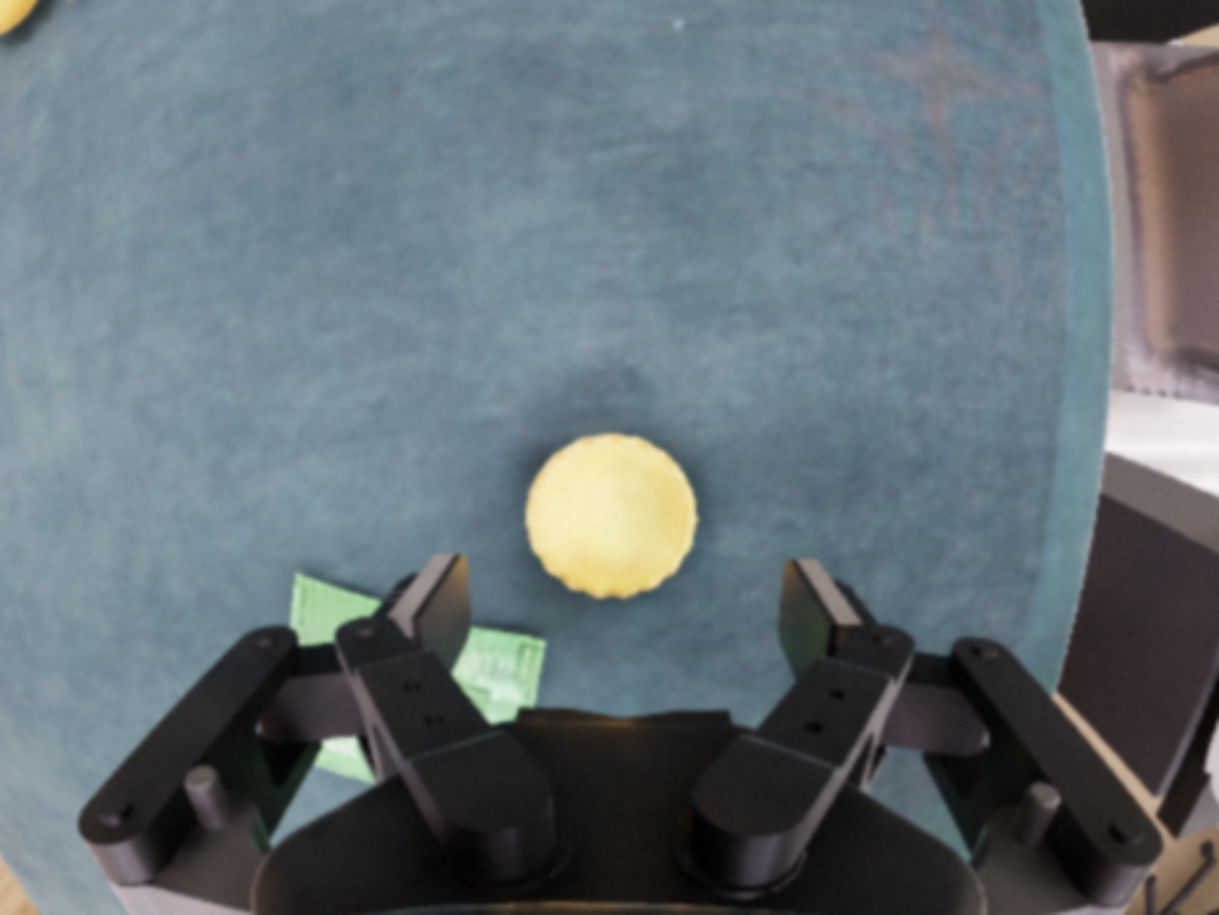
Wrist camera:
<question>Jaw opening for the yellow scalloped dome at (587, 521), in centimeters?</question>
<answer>roughly 4.7 centimeters</answer>
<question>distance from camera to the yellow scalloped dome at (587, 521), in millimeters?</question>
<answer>roughly 195 millimeters</answer>
